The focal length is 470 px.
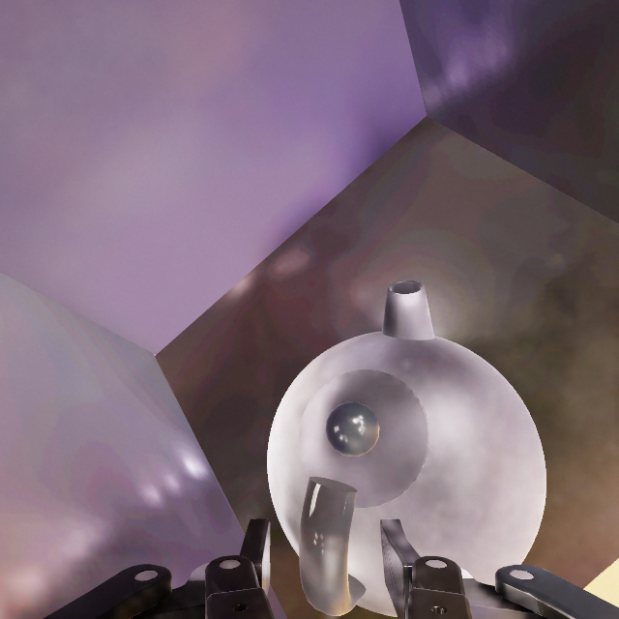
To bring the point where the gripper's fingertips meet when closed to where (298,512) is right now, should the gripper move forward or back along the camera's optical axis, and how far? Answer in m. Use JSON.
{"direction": "forward", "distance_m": 0.023}

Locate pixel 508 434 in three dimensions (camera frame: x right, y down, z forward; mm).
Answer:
(76, 48, 179)

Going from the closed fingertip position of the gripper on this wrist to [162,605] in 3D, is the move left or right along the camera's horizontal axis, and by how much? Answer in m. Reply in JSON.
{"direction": "left", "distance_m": 0.040}

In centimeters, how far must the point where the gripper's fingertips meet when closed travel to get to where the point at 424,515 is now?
3.6

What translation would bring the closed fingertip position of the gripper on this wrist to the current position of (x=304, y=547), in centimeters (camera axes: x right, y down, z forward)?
(-0.8, -0.2, -0.4)

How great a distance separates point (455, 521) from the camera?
6.43 inches

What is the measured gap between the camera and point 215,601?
0.091m

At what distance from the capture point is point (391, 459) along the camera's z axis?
0.168 m

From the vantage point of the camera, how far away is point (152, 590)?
105 mm

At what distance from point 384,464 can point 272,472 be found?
0.187 feet

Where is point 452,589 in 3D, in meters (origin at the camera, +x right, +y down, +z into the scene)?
(0.032, 0.062, 0.104)

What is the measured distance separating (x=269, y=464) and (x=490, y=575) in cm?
9.7

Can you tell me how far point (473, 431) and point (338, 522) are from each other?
6.0 cm

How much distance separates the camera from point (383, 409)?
0.578 feet

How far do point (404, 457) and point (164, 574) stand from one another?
8.9cm

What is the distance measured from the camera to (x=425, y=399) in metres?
0.177

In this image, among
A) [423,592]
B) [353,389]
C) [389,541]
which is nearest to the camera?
[423,592]

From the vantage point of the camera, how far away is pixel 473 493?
0.541ft

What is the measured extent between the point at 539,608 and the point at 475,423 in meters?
0.078

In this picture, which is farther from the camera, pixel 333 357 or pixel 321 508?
pixel 333 357

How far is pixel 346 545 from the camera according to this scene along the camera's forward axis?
0.154 meters

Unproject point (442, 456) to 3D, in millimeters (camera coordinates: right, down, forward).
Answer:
(47, 53, 167)

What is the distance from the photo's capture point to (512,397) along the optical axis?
0.198 meters

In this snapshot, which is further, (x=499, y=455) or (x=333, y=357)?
(x=333, y=357)

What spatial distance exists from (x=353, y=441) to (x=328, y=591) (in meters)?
0.050

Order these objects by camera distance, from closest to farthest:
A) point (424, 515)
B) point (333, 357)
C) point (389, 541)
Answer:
point (389, 541) → point (424, 515) → point (333, 357)

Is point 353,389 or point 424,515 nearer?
point 424,515
